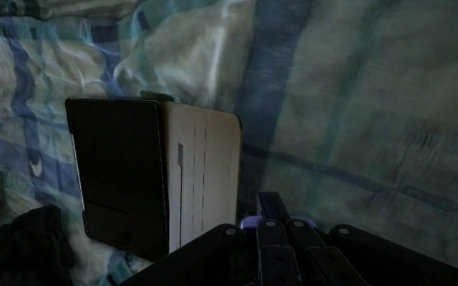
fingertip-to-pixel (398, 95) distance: 18 centimetres
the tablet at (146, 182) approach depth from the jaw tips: 29 centimetres
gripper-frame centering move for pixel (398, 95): 13 centimetres right, 6 centimetres up
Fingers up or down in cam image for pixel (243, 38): Up
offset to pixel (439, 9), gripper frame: 15 centimetres right, 13 centimetres up, 8 centimetres forward
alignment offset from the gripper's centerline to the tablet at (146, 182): 15 centimetres left, 10 centimetres down
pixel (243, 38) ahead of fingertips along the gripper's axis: 18 centimetres
